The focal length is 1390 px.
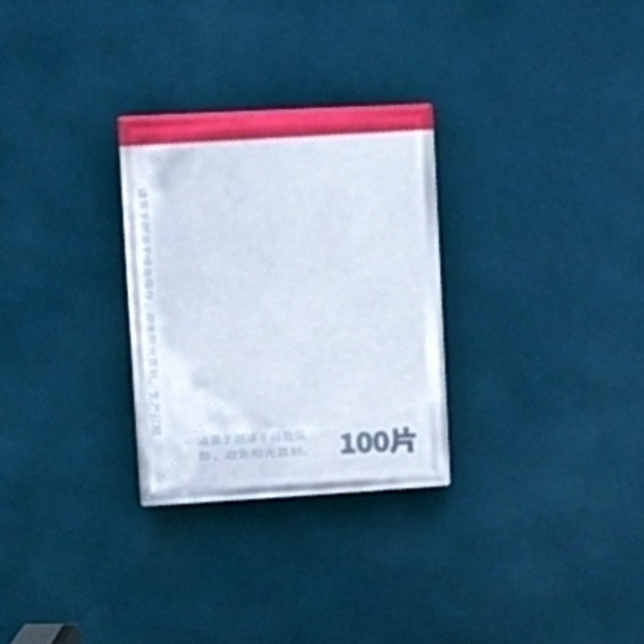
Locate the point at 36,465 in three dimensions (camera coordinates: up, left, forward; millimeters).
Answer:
(-32, 64, 314)

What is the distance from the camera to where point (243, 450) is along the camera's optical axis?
0.969ft

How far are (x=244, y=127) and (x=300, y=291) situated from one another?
1.42 inches

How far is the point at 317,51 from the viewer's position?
1.010 feet

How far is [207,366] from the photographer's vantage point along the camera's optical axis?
29.4 cm

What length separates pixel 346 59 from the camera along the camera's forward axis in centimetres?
30.8

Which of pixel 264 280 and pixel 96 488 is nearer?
pixel 264 280

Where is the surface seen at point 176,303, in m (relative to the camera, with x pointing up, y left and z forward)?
(0.004, 0.031, 0.293)

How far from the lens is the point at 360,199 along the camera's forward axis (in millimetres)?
292

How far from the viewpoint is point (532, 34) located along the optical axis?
0.31 meters

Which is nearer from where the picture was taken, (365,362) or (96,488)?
(365,362)

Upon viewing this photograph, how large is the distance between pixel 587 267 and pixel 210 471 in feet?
0.31

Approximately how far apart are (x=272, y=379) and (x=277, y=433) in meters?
0.01

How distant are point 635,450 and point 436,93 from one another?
0.09 m

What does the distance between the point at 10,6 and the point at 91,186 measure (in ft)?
0.14

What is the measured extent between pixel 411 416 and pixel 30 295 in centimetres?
8.9

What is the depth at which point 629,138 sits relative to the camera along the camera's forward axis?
1.016 feet

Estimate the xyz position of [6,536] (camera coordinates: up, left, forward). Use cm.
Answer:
(-4.8, 7.1, 31.5)

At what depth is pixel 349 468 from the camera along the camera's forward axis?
29.6cm

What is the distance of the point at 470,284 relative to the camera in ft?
1.02
